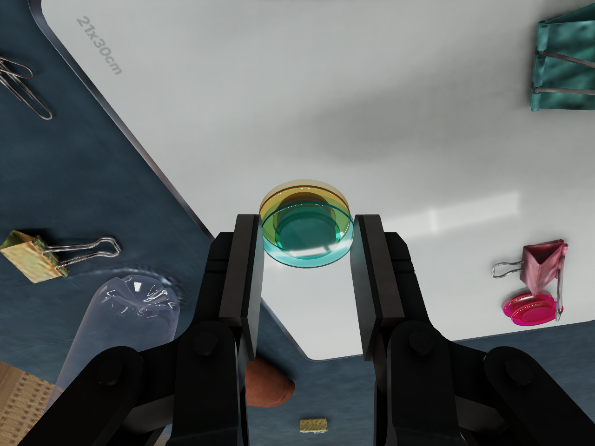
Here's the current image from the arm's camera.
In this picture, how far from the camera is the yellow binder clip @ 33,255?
approx. 206 mm
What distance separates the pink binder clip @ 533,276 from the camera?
approx. 210 mm
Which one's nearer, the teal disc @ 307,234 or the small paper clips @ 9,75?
the teal disc
